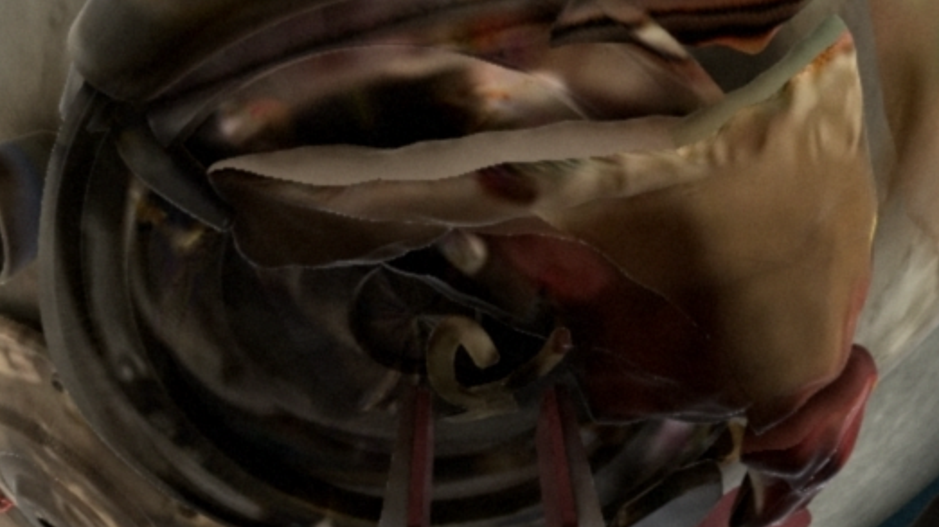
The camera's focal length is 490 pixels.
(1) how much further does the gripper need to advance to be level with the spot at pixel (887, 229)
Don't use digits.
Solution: five centimetres
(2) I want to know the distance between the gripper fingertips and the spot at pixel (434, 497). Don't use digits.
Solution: seven centimetres
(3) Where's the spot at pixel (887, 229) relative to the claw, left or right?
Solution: right
